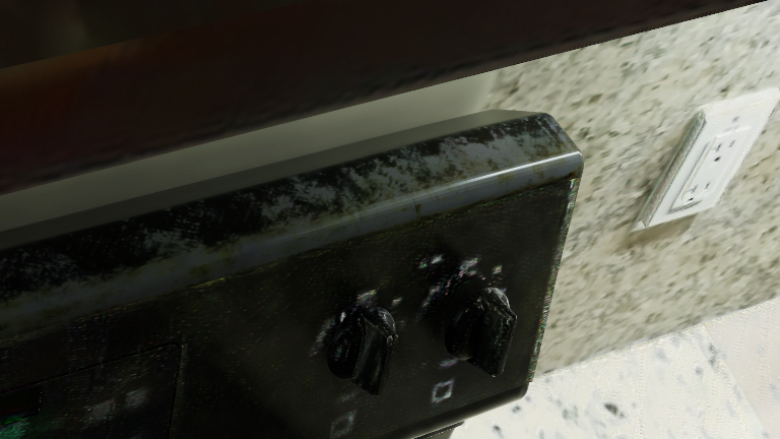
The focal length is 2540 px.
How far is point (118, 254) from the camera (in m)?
1.20
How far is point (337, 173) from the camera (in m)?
1.30
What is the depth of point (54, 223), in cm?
123.0
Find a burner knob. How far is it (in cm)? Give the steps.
Position in the image: (351, 357)
Opposite edges: (332, 340), (393, 355)
Size in the image = sqrt((393 - 332)^2 + (355 - 340)^2) = 63 px
True size: about 3.3 cm
Distance = focal length * true size / size in the image = 2540 * 3.3 / 63 = 133.0 cm
